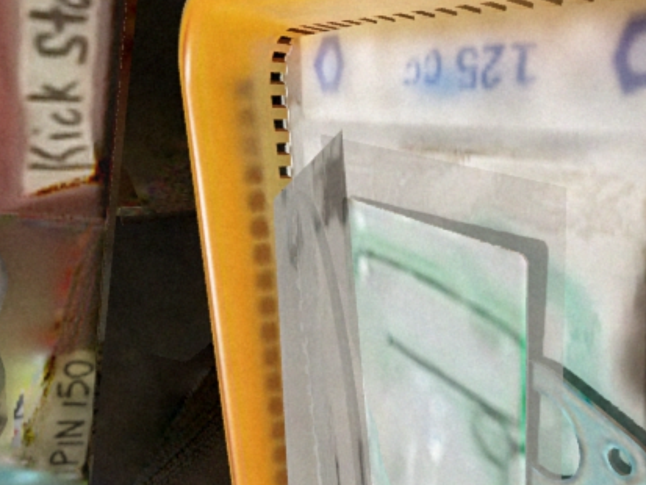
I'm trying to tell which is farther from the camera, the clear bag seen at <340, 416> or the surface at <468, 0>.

surface at <468, 0>

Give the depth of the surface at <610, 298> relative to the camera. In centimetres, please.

17.2

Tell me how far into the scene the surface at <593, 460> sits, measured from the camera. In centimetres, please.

18.0

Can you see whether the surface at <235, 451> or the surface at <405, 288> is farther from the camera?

surface at <235, 451>

